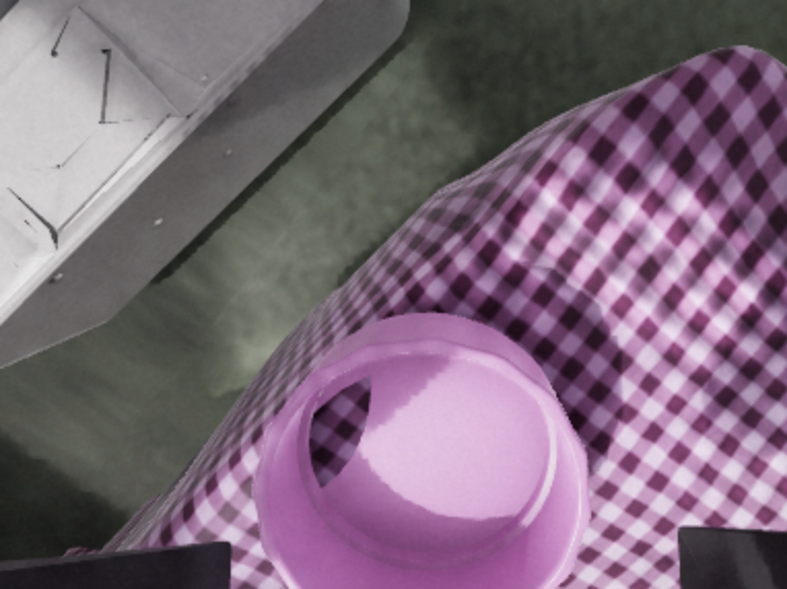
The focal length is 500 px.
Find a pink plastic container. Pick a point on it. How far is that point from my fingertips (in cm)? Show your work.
Where the fingertips would meet: pixel (455, 569), depth ~ 9.9 cm
Pink plastic container: pixel (505, 470), depth ~ 12.4 cm
Ahead = object depth - fingertip depth = 12.4 - 9.9 = 2.5 cm
Right of the fingertips ~ 1.2 cm
Down from the fingertips ~ -0.8 cm
Distance = sqrt(ahead**2 + right**2 + down**2) = sqrt(2.5**2 + 1.2**2 + (-0.8)**2) = 2.9 cm
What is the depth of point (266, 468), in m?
0.10
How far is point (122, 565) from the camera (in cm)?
6.8
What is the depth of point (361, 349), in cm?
9.8
